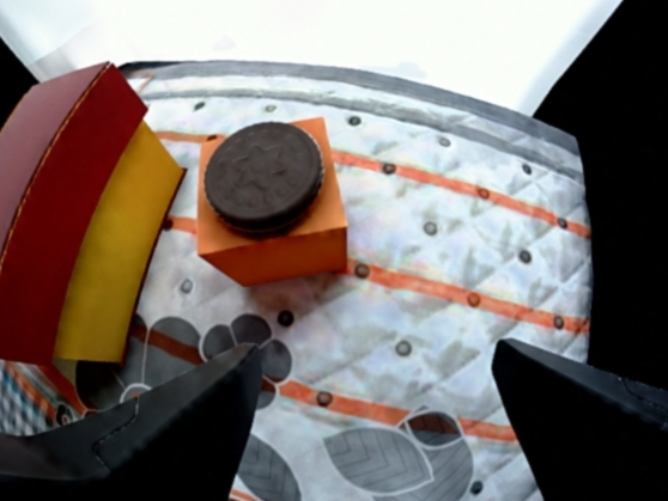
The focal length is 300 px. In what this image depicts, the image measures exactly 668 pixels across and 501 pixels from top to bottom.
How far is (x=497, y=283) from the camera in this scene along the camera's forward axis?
0.511 ft

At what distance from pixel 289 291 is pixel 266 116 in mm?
130

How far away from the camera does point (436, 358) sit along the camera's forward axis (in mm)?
146

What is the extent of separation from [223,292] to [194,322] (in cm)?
2.5

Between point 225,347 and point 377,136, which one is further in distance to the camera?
point 377,136

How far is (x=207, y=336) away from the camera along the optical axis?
0.505ft

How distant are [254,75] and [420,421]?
0.907 feet

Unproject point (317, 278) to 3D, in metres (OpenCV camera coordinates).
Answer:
(-0.009, 0.015, 0.163)

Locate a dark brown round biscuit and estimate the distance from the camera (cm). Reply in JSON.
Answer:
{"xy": [240, 175], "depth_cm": 10.7}

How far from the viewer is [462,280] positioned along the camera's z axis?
0.158 m

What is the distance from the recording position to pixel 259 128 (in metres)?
0.115

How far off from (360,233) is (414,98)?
120 millimetres

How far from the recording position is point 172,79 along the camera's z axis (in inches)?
9.11

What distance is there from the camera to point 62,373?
0.476 feet

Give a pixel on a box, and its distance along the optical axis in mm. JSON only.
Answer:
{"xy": [93, 219], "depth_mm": 117}

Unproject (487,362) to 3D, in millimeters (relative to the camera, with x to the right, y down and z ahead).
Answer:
(83, 62, 142)

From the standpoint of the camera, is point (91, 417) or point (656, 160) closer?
point (91, 417)

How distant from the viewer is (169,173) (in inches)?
6.80

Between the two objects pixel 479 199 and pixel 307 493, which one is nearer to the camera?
pixel 307 493
